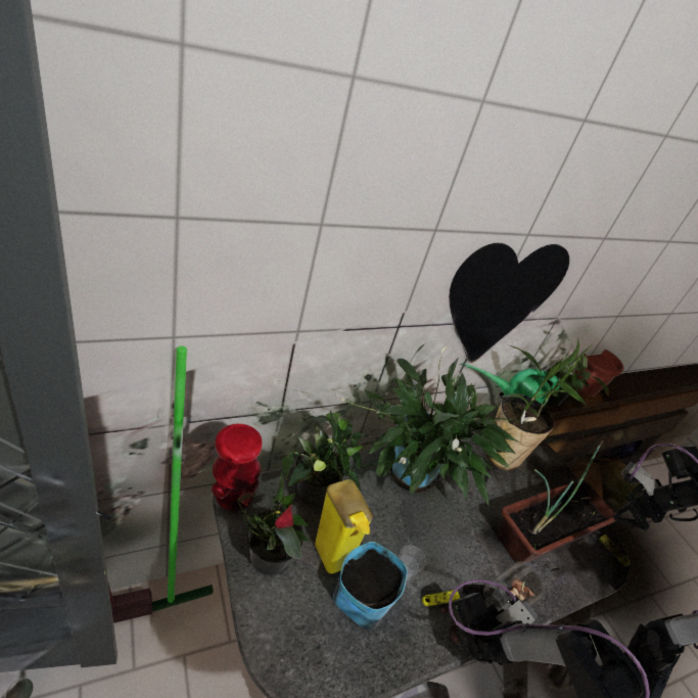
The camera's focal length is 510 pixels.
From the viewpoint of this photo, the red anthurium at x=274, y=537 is 1.2 m away.
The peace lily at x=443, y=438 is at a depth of 1.3 m.
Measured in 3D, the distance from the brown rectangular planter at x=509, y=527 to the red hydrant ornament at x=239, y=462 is 0.8 m.
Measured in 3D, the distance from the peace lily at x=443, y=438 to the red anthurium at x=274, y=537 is 0.5 m.
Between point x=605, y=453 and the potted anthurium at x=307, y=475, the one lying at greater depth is point x=605, y=453.
